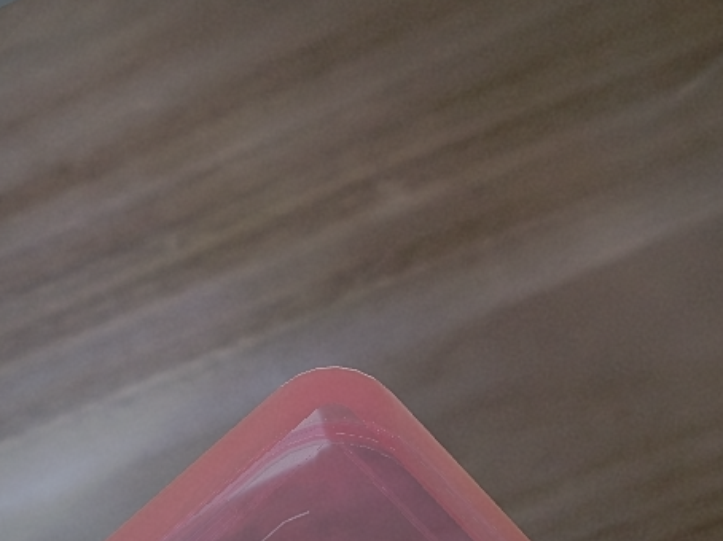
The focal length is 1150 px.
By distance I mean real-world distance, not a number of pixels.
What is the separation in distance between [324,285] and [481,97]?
41 mm

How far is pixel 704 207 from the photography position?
0.193 m

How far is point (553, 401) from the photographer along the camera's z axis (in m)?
0.199

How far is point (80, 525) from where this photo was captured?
0.201m

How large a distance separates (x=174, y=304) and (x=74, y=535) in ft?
0.148

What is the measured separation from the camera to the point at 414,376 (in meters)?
0.197

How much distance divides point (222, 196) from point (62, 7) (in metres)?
0.040

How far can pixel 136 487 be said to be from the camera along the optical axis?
200mm

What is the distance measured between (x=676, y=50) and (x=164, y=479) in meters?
0.112

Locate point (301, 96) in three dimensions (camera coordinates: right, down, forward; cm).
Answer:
(-1.0, -2.8, 18.8)

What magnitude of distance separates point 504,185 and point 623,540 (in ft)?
0.218

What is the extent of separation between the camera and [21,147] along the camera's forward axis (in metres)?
0.188

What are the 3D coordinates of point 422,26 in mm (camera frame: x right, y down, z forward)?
(10, -40, 186)

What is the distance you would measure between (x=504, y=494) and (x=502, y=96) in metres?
0.069

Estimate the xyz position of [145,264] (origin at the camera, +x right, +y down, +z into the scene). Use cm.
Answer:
(-3.6, -0.1, 19.3)

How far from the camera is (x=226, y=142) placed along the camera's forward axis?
189 mm

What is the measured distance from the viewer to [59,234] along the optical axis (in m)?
0.191

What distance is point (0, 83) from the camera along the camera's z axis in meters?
0.186
